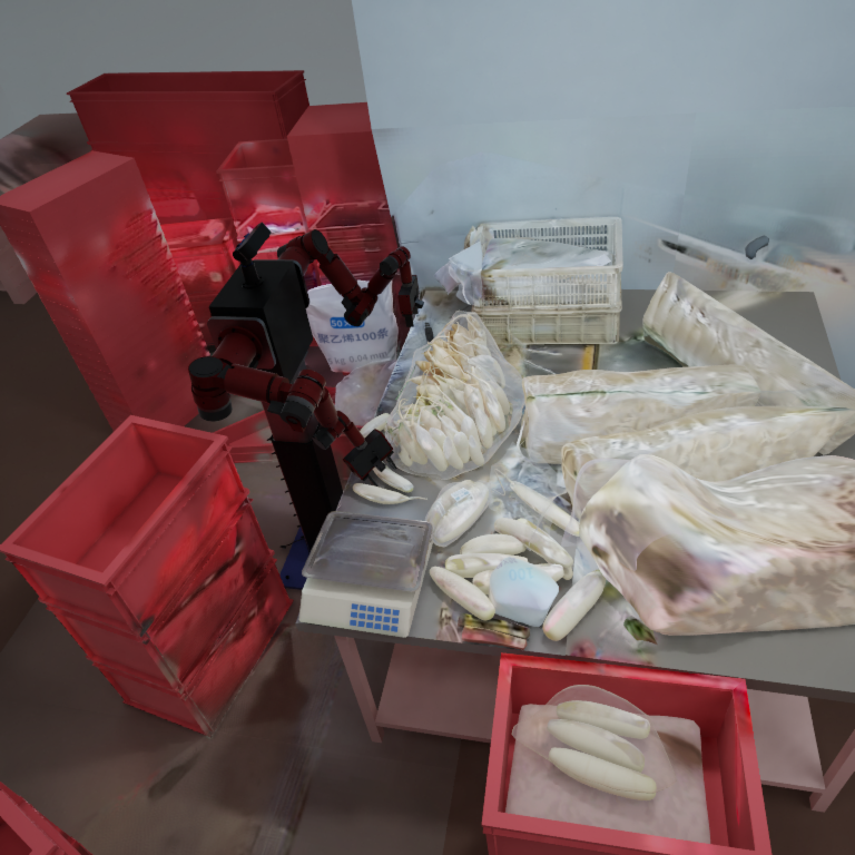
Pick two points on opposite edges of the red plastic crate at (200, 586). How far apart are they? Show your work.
Real size: about 80.7 cm
Edge pixels: (87, 658), (249, 498)
Size in the image = sqrt((249 - 87)^2 + (658 - 498)^2) = 228 px
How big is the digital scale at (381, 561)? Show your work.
Real size: about 35.3 cm
Edge pixels: (305, 562), (422, 580)
Size in the image = sqrt((422 - 305)^2 + (580 - 562)^2) = 118 px
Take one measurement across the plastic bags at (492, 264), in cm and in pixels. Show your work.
Real size: about 58.9 cm
Edge pixels: (438, 282), (576, 239)
Size in the image = sqrt((576 - 438)^2 + (282 - 239)^2) = 145 px
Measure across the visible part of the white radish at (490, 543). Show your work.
Real size: about 17.6 cm
Edge pixels: (464, 543), (524, 545)
Size in the image = sqrt((524 - 464)^2 + (545 - 543)^2) = 60 px
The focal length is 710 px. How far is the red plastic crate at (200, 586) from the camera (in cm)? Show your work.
Distance = focal length * real size / size in the image = 710 * 80.7 / 228 = 251.3 cm
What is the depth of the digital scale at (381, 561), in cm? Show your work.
Distance = focal length * real size / size in the image = 710 * 35.3 / 118 = 212.4 cm
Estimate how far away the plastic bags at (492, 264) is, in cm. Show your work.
Distance = focal length * real size / size in the image = 710 * 58.9 / 145 = 288.4 cm
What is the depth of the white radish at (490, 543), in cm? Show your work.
Distance = focal length * real size / size in the image = 710 * 17.6 / 60 = 208.3 cm
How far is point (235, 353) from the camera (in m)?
2.13
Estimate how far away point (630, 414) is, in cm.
225.1
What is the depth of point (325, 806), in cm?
243.0
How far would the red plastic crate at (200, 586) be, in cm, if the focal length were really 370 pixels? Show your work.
Distance = focal length * real size / size in the image = 370 * 80.7 / 228 = 131.0 cm
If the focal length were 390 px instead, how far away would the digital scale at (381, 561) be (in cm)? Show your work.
Distance = focal length * real size / size in the image = 390 * 35.3 / 118 = 116.7 cm
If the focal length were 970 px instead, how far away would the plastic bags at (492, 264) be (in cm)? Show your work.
Distance = focal length * real size / size in the image = 970 * 58.9 / 145 = 394.0 cm
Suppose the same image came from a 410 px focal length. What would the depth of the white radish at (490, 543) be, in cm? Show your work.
Distance = focal length * real size / size in the image = 410 * 17.6 / 60 = 120.3 cm
